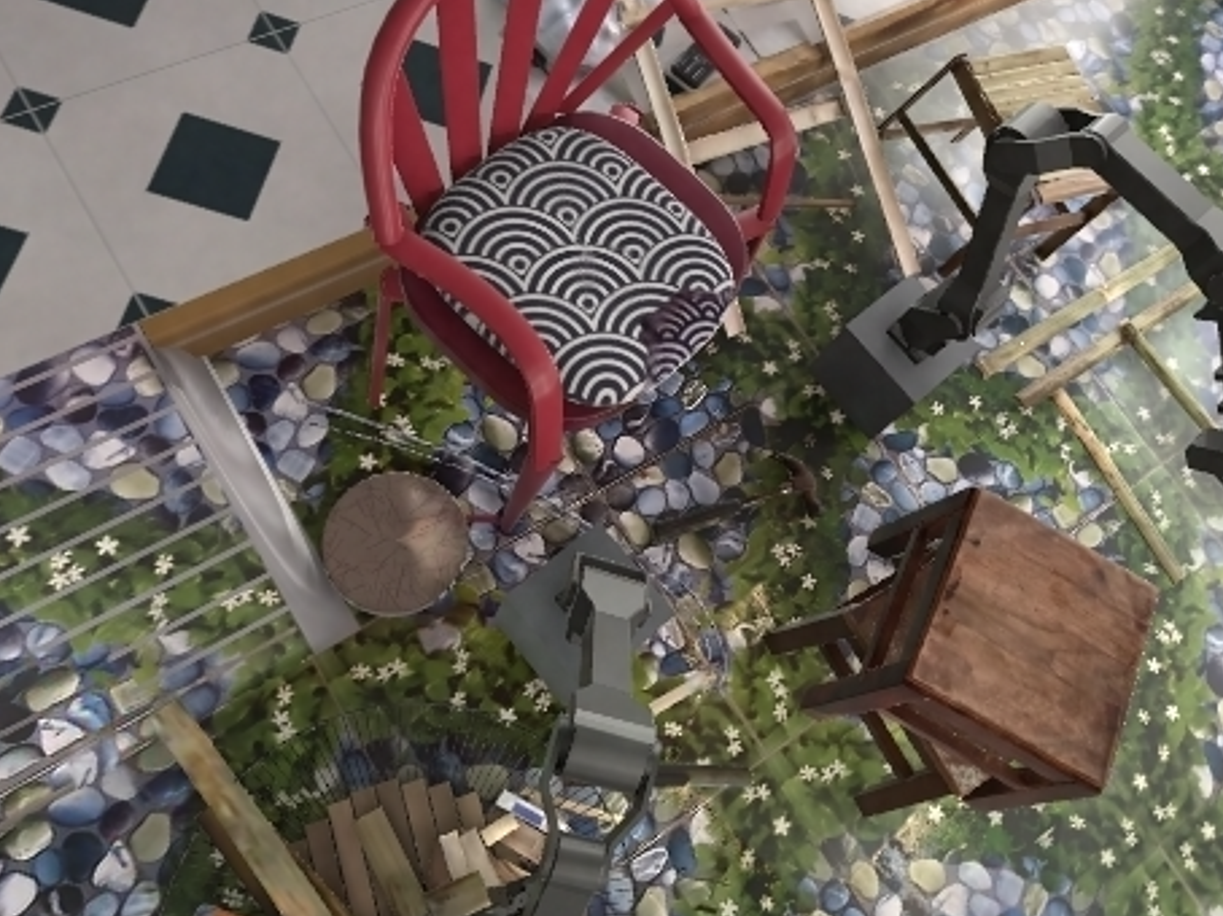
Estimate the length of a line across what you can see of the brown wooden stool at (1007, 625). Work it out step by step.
True size ~ 26.2 cm
Endpoints: (940, 748), (1060, 530)
Size in the image = sqrt((1060 - 940)**2 + (748 - 530)**2) = 249 px
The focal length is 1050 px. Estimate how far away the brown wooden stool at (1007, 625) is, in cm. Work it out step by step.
Depth = focal length * true size / size in the image = 1050 * 26.2 / 249 = 110.5 cm
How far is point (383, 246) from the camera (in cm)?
96.8
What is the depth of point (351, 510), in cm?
128.0
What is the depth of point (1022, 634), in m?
1.054
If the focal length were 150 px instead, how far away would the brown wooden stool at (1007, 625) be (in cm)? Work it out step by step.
Depth = focal length * true size / size in the image = 150 * 26.2 / 249 = 15.8 cm
